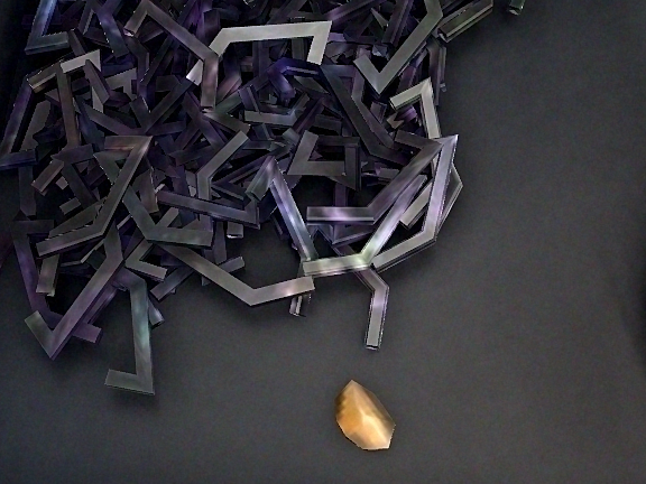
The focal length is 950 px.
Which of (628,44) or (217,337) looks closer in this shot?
(217,337)

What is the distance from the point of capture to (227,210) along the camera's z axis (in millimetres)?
212

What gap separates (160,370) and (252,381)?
0.068ft

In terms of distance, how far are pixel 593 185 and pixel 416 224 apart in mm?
42

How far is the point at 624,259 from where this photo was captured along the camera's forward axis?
215 millimetres

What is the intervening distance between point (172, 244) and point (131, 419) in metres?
0.039

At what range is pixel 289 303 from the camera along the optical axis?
0.214 m

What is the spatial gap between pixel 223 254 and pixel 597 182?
89 mm

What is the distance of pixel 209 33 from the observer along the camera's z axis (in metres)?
0.225

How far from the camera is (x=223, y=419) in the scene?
204 mm

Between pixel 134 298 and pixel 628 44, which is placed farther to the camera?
pixel 628 44

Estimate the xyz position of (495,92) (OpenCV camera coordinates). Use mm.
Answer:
(42, -37, 234)

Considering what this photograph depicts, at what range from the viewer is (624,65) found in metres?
0.236

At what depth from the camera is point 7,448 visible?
20.3 cm

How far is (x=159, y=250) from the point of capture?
0.696 feet

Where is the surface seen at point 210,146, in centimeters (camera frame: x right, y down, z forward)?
(-2.6, -2.2, 22.0)

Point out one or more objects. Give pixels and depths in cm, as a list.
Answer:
- small tan scrap (354, 403): 20.1 cm
